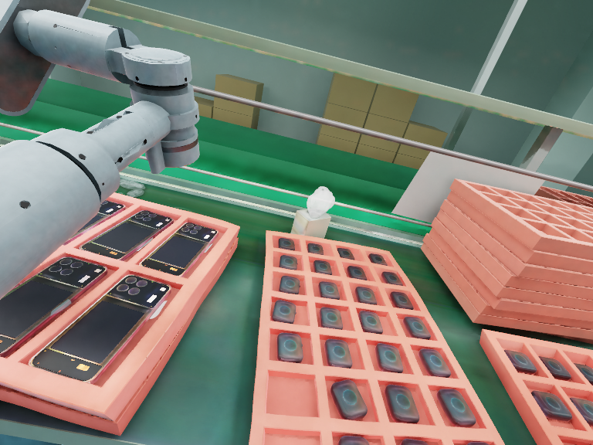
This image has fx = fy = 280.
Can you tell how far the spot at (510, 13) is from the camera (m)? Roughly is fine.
Approximately 0.92 m

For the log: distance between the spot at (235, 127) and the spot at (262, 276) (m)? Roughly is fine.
Approximately 1.32 m

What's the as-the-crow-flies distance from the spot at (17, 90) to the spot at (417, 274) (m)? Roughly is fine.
Approximately 0.78 m

